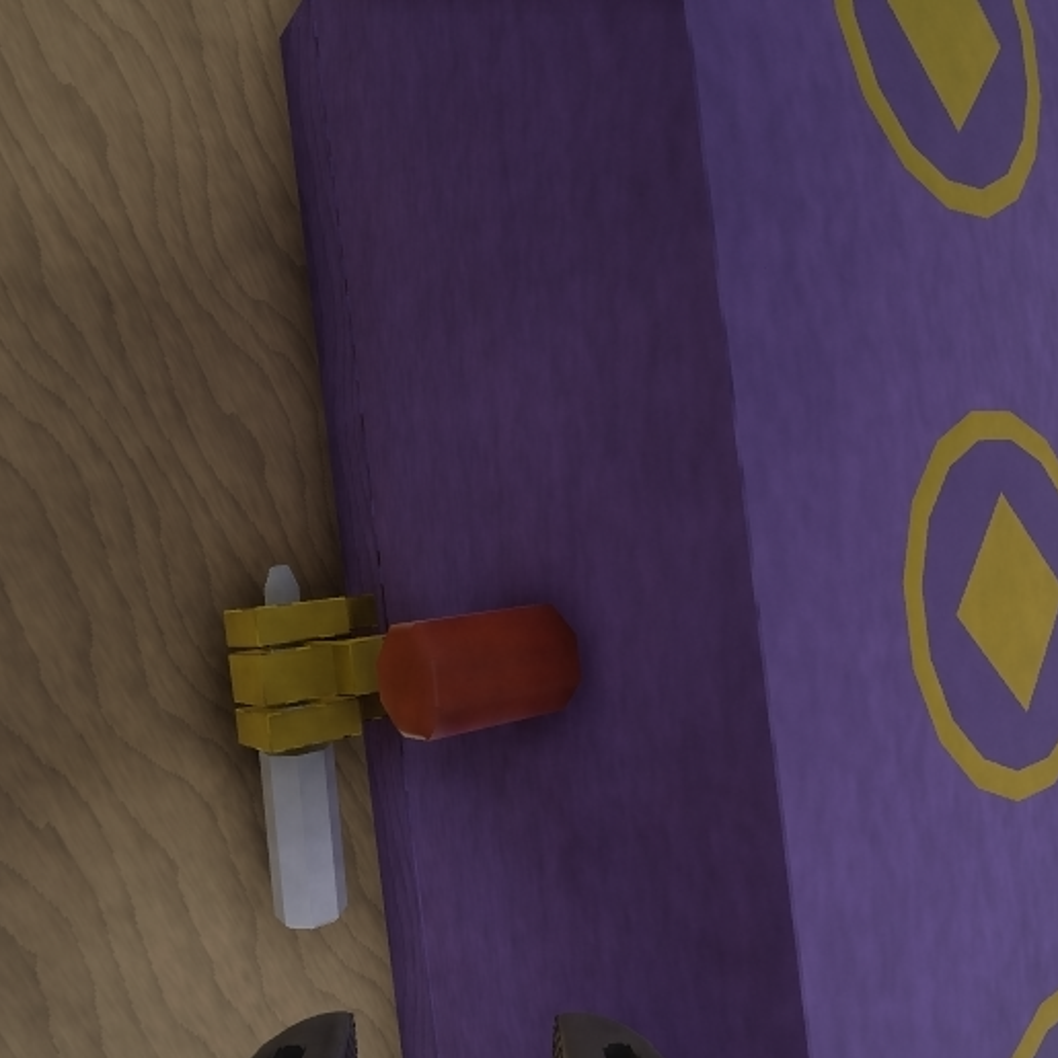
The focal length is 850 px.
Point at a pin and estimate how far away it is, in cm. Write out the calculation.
Position in the image: (317, 867)
Endpoints: (267, 839), (340, 832)
Apparent size = sqrt((340 - 267)^2 + (839 - 832)^2) = 73 px
Actual size ≈ 1.3 cm
Distance from the camera = focal length * actual size / apparent size = 850 * 1.3 / 73 = 15.1 cm
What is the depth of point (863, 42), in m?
0.108
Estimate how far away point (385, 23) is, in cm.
14.0
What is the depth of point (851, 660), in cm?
9.9
